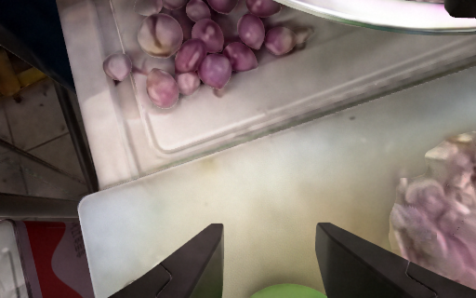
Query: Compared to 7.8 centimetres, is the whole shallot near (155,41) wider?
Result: No.
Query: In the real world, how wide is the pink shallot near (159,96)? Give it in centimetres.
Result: 2.3 centimetres.
